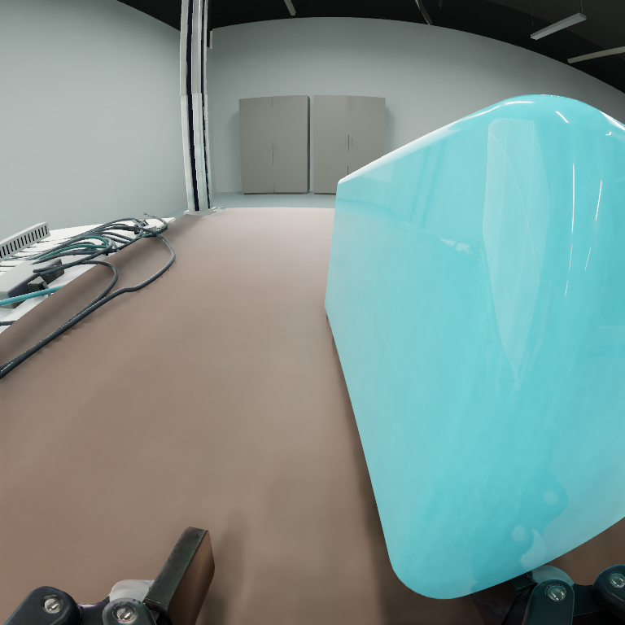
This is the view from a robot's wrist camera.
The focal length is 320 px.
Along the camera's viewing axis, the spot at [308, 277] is 12.7 inches out.
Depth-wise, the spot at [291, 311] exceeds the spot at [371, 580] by 6.9 inches.
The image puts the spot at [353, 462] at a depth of 5.4 inches.
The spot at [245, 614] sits 2.9 inches from the camera.
